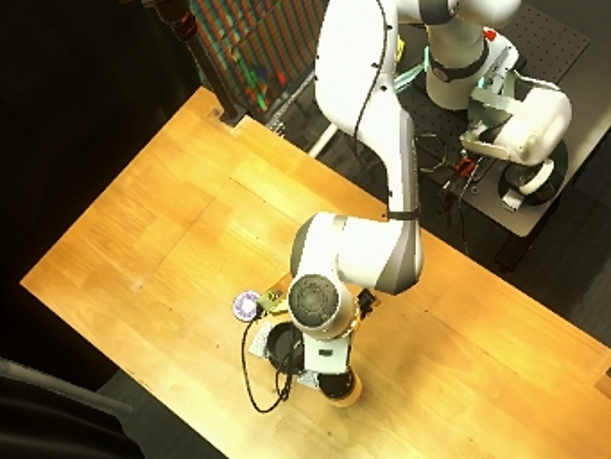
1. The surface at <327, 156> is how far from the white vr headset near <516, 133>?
Around 4.3 ft, point to point.
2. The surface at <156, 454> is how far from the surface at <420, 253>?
Around 5.3 ft, point to point.
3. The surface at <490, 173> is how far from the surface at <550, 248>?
Around 2.9 ft, point to point.
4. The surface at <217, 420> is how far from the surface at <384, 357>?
Around 1.1 ft, point to point.
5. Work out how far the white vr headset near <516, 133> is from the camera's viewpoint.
It's roughly 4.6 ft from the lens.
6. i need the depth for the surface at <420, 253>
I'd estimate 3.5 ft.
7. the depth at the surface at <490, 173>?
Close to 5.3 ft.
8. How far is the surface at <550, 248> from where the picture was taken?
Depth: 7.8 ft.
